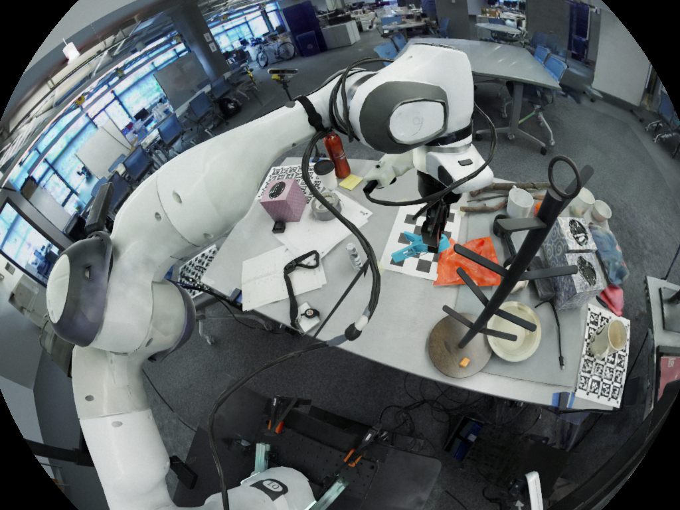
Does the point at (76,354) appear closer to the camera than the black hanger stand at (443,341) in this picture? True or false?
true
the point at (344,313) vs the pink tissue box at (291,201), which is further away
The pink tissue box at (291,201) is further away.
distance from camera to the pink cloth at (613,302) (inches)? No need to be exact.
Estimated at 17 in.
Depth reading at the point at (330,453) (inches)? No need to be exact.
Estimated at 17 in.
